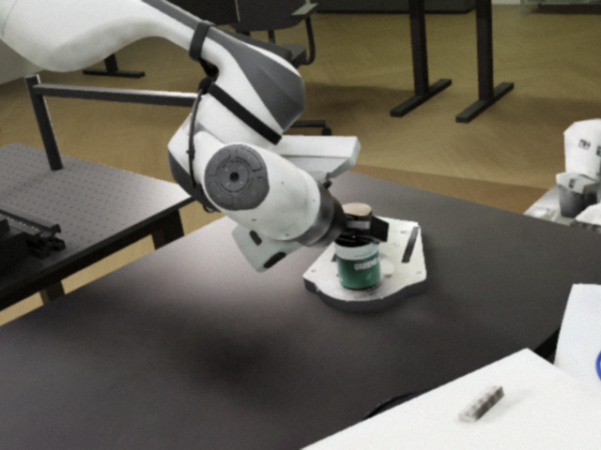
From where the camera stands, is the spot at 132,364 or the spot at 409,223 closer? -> The spot at 132,364
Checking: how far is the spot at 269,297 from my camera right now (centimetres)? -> 117.8 centimeters
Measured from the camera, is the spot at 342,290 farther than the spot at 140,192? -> No
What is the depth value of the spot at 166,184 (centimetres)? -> 162.9 centimeters
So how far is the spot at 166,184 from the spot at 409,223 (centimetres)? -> 58.0 centimeters
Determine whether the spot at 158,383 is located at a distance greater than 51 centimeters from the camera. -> Yes
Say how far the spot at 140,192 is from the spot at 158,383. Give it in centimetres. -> 66.6 centimeters
